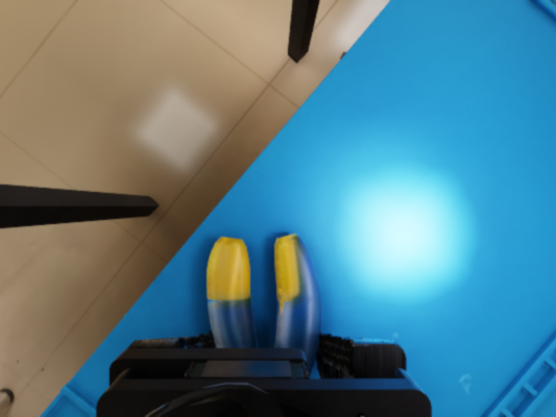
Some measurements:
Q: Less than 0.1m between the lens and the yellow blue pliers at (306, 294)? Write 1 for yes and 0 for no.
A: 0
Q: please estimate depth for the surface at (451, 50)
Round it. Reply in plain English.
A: Approximately 0.20m.
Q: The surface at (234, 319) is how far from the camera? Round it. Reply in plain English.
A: 0.18m.
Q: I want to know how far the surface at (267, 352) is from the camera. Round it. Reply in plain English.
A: Its depth is about 0.12m.
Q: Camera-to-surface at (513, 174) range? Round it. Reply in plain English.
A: Depth: 0.20m.
